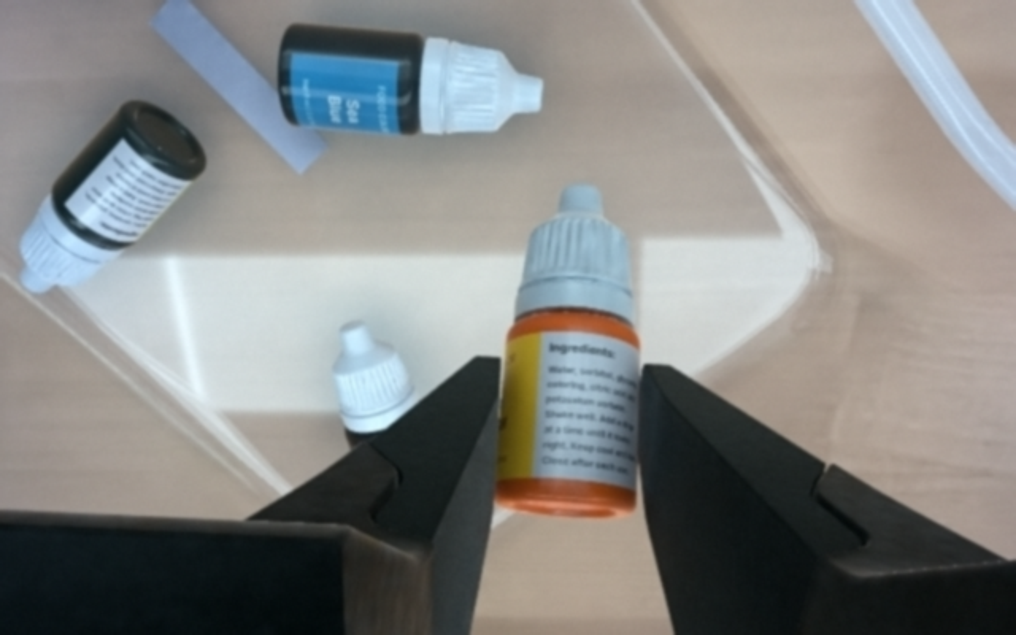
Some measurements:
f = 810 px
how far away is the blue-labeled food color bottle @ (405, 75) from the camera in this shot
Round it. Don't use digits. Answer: six inches
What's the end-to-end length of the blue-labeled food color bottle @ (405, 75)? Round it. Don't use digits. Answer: two inches
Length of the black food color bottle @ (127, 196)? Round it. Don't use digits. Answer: one inch
